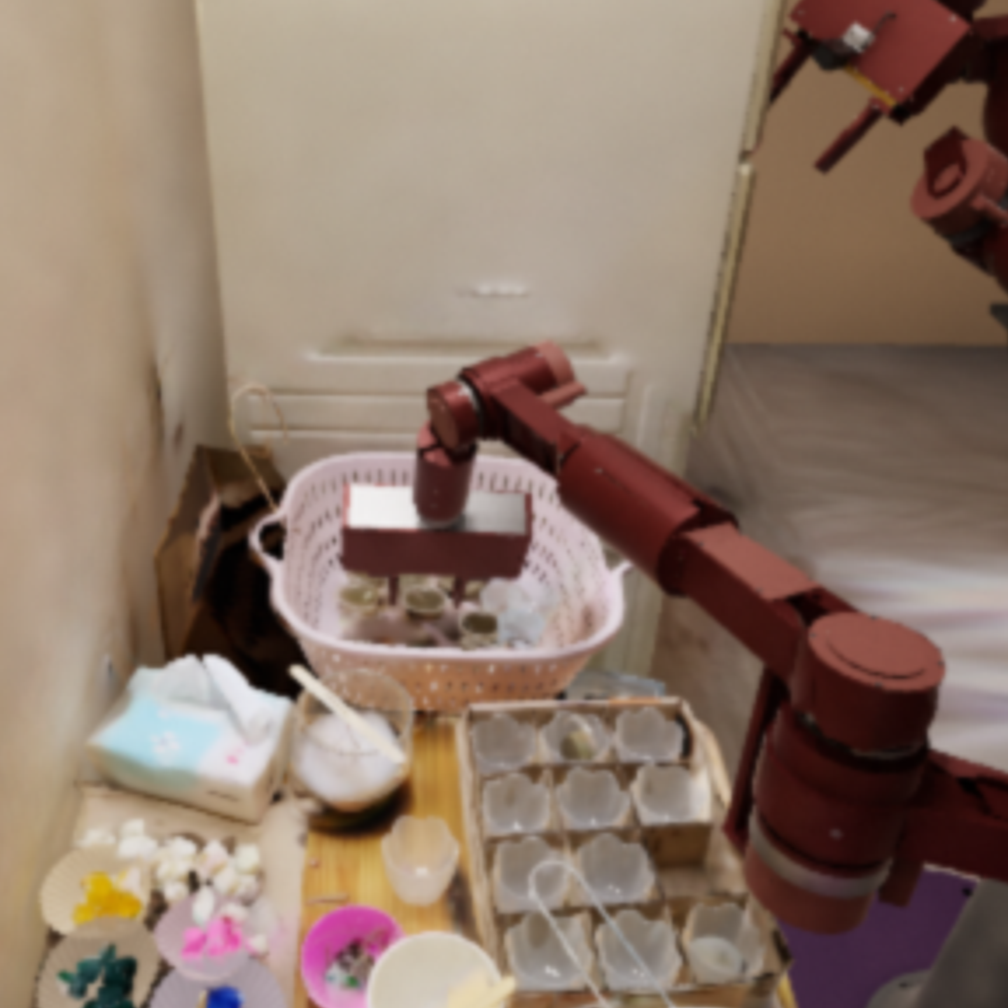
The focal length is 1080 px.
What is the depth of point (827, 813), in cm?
51.4
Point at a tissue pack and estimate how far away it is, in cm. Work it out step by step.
Pixel: (138, 750)
Endpoints: (173, 804), (212, 654)
Apparent span = sqrt((212 - 173)**2 + (804 - 654)**2) = 155 px
Actual span ~ 12.0 cm
Distance = focal length * actual span / apparent span = 1080 * 12.0 / 155 = 83.6 cm
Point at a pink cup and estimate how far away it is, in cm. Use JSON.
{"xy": [320, 957], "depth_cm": 74.0}
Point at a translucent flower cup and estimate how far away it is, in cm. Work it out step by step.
Pixel: (712, 922)
Endpoints: (682, 943), (758, 943)
Apparent span = 758 - 682 = 76 px
Actual span ~ 5.0 cm
Distance = focal length * actual span / apparent span = 1080 * 5.0 / 76 = 71.1 cm
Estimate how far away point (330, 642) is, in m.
0.867
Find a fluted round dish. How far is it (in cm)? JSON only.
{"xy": [176, 992], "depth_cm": 71.5}
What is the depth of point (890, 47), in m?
1.008
